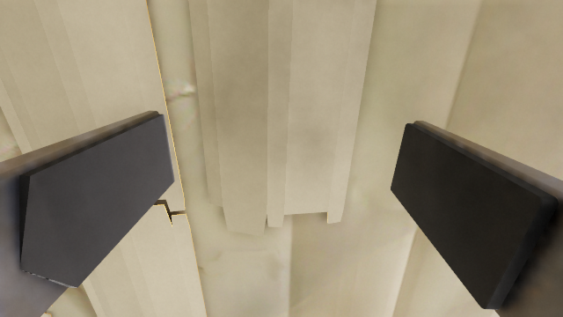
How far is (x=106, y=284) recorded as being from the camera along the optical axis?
0.17 metres

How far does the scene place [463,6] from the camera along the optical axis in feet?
0.34

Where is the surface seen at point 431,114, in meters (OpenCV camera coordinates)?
(0.077, -0.023, 0.124)

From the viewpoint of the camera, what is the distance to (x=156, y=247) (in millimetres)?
158

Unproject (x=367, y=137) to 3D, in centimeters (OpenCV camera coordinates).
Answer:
(4.6, -1.1, 13.0)

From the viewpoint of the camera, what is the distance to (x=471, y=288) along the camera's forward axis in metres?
0.06

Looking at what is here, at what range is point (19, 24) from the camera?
0.11m

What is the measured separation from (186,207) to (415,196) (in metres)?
0.13

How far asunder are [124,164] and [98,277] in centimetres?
16.0

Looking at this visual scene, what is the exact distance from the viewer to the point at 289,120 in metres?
0.12

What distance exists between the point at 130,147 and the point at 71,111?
8.3 centimetres

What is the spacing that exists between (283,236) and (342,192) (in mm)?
49

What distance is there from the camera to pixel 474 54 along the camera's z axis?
0.11 m

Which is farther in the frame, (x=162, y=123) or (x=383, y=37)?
(x=383, y=37)

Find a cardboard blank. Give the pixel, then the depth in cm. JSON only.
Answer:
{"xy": [252, 132], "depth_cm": 12.2}

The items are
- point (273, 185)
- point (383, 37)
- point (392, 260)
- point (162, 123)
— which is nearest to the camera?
point (162, 123)

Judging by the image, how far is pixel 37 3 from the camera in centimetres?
10.3

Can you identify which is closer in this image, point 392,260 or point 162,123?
point 162,123
